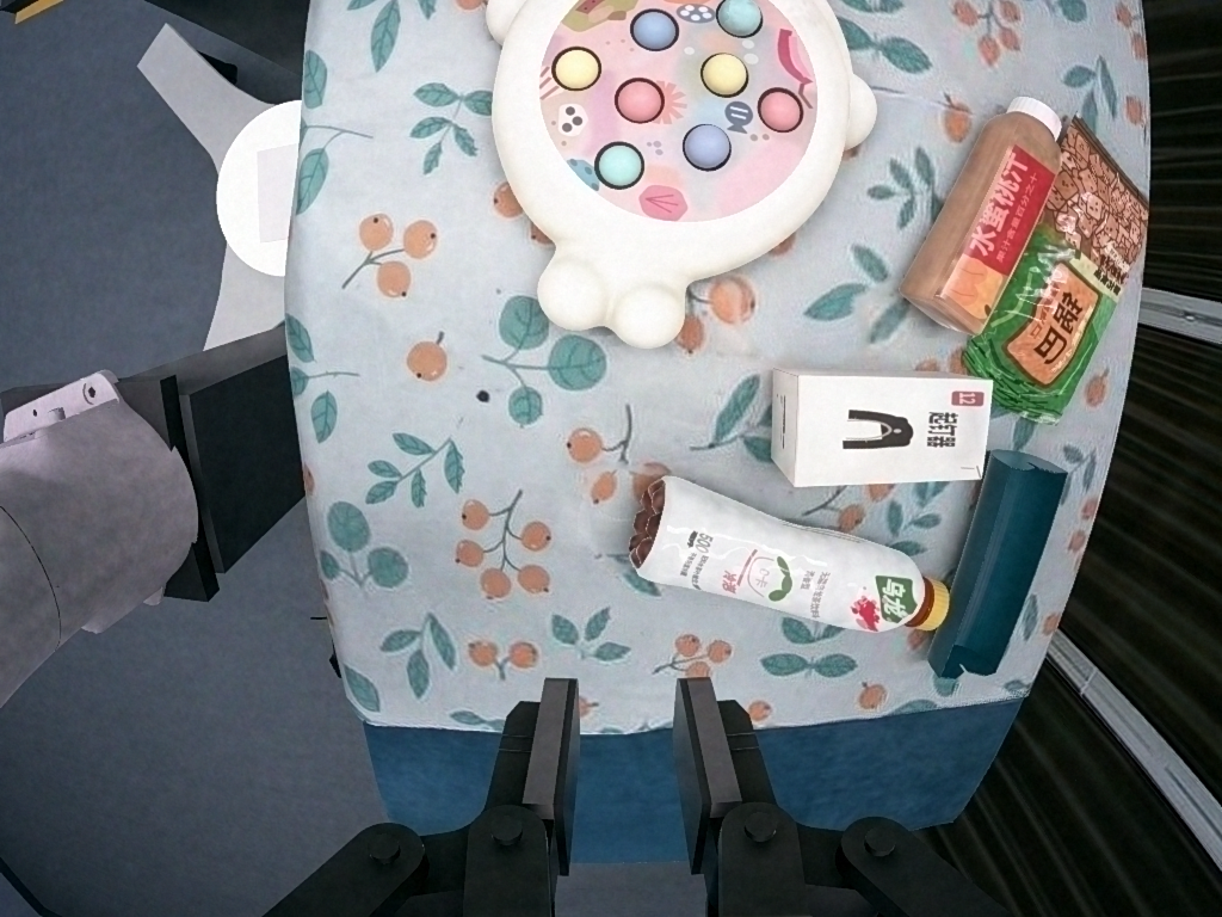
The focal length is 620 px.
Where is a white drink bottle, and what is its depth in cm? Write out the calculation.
Position in the image: (789, 572)
Endpoints: (768, 606), (795, 524)
Size in the image = √((795 - 768)² + (606 - 524)²) = 86 px
Physical size ≈ 5.2 cm
Distance from the camera = focal length × physical size / size in the image = 620 × 5.2 / 86 = 37.5 cm
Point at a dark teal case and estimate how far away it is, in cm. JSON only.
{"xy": [1029, 485], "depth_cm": 38.1}
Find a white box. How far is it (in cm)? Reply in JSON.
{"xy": [841, 419], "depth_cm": 31.3}
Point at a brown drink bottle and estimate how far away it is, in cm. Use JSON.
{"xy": [957, 247], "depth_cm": 29.7}
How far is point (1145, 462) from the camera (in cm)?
65.1
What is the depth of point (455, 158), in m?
0.318
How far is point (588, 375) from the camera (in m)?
0.362
